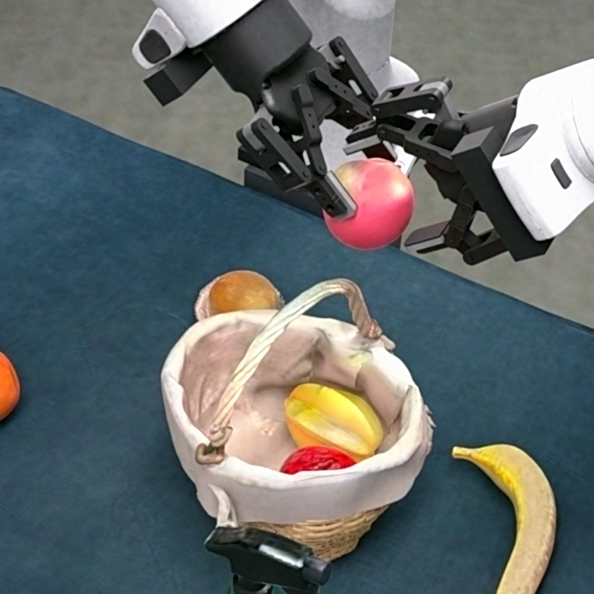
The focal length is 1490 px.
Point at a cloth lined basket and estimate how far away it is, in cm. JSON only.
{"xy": [240, 379], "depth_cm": 115.9}
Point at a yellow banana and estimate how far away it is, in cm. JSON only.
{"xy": [539, 534], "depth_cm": 125.2}
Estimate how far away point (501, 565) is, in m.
1.275
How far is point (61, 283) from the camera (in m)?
1.492
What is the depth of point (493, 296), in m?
1.533
